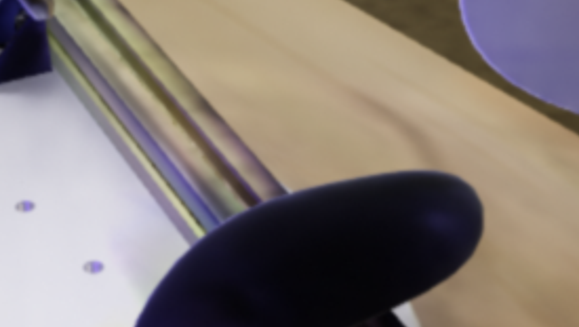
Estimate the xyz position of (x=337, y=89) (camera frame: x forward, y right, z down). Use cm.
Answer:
(57.0, 1.8, -2.7)

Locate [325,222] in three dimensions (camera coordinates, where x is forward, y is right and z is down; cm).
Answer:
(40.0, 0.9, 1.5)

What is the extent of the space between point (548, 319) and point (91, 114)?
0.176 meters

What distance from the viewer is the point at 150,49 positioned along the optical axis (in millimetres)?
524

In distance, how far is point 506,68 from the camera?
369mm

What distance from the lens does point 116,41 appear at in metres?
0.542

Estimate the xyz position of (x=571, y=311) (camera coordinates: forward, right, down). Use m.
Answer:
(0.463, 0.086, 0.045)

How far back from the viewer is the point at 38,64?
1.816 ft

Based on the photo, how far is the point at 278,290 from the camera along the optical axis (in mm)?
373

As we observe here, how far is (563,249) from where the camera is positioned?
19.25 inches

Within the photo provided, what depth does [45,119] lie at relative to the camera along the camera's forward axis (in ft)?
1.751

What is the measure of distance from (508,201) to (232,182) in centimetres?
10.0

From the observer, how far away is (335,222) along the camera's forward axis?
15.78 inches

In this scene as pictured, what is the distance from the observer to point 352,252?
15.40 inches
